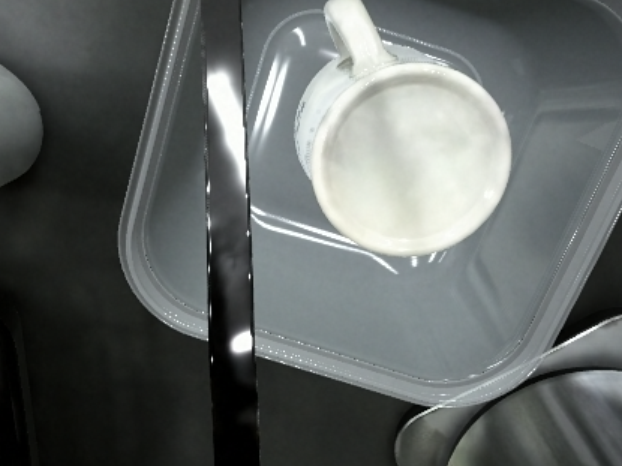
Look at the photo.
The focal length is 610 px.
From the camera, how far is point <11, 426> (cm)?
~34.4 cm.
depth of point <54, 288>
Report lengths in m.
~0.334 m.
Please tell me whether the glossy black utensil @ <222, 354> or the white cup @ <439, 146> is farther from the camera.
The white cup.
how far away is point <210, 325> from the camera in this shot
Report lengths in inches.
~5.0 in.
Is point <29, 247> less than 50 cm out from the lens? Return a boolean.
True
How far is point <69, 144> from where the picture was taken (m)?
~0.309 m.
